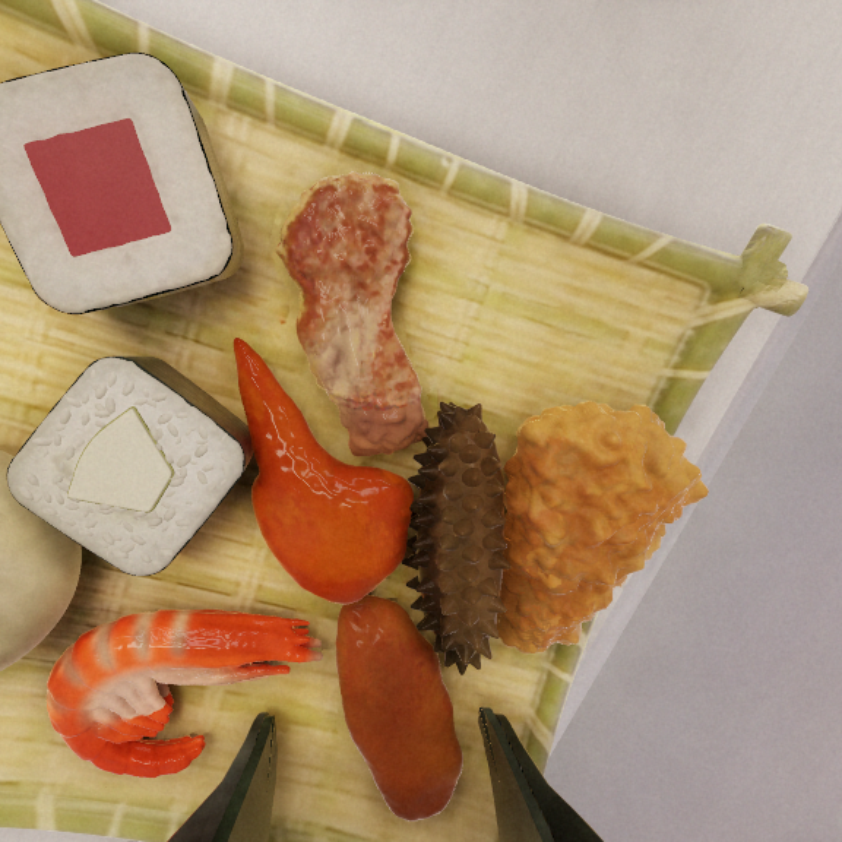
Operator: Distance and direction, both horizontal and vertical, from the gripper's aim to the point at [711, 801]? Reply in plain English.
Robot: Aligning the claw with the point at [711, 801] in the gripper frame takes 120 mm to the right and 31 mm down.
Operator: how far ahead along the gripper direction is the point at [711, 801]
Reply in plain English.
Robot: Along where the gripper points, the separation between its tips and the point at [711, 801] is 28 mm.
